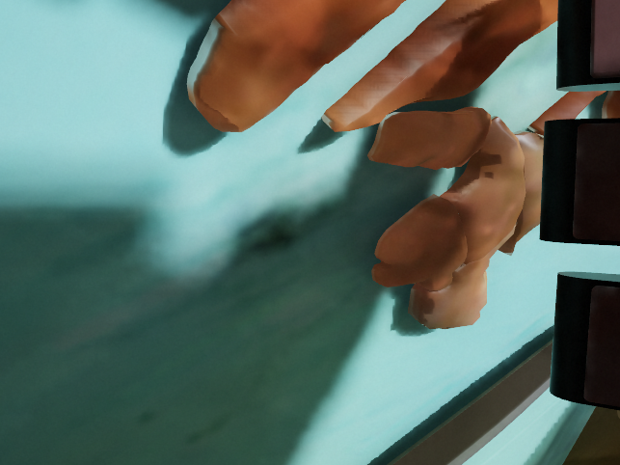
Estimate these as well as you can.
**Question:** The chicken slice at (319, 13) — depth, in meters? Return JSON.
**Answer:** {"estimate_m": 0.134}

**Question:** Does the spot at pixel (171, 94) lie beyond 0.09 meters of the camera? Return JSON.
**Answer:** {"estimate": true}

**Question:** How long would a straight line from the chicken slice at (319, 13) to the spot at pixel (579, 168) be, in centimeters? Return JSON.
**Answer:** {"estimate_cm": 6.1}

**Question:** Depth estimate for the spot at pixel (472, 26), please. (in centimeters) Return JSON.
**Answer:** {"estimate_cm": 15.7}

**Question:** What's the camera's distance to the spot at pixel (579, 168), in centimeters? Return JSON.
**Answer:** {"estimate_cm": 14.0}

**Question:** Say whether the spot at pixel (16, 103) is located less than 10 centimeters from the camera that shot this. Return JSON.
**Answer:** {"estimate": false}

